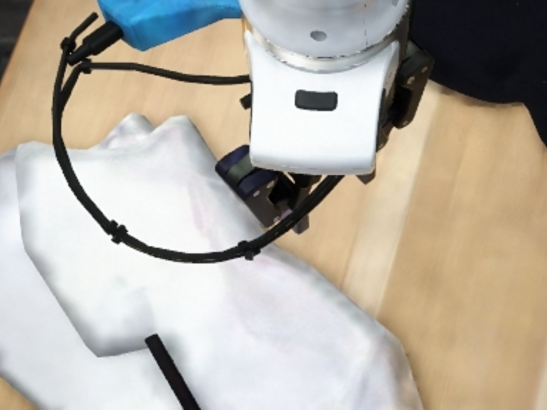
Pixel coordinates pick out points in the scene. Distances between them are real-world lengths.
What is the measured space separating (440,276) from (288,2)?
36.7 cm

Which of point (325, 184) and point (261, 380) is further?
point (261, 380)

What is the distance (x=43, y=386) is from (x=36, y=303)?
0.06m

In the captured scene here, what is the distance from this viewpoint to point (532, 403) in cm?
128.6

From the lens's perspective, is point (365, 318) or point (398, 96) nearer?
point (398, 96)

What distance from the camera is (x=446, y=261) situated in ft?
4.38

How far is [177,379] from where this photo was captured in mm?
1293

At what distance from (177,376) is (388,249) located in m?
0.16

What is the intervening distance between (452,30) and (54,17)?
0.27 meters

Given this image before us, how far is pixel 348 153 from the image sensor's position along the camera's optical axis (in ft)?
3.42

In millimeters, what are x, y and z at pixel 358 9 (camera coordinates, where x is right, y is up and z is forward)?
(41, 94, 1015)

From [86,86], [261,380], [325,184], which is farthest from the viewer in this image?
[86,86]

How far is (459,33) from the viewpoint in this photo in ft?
4.63

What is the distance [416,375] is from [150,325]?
16.8cm

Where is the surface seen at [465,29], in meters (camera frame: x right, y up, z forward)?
(0.128, 0.118, 1.411)

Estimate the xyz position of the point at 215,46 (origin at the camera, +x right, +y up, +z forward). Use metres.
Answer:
(-0.039, 0.107, 1.417)

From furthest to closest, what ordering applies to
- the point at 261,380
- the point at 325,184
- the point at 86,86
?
the point at 86,86, the point at 261,380, the point at 325,184

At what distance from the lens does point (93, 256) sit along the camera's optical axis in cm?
133.5

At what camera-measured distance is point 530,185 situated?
4.454 ft

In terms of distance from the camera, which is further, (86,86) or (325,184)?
(86,86)

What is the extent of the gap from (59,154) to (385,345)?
0.29m

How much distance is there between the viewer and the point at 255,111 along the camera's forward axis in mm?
1050

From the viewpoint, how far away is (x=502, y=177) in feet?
4.47
